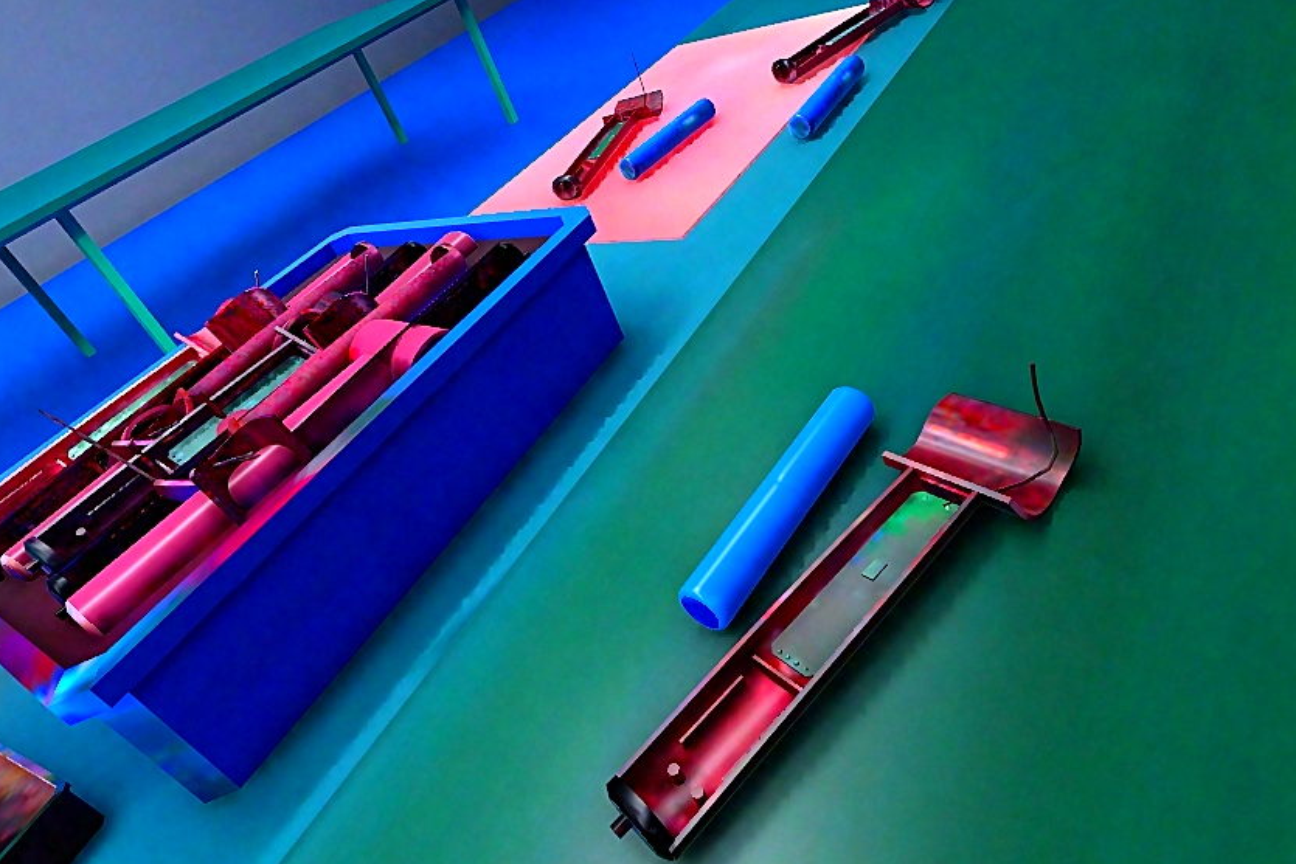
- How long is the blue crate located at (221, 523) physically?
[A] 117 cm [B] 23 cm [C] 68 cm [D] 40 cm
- [D] 40 cm
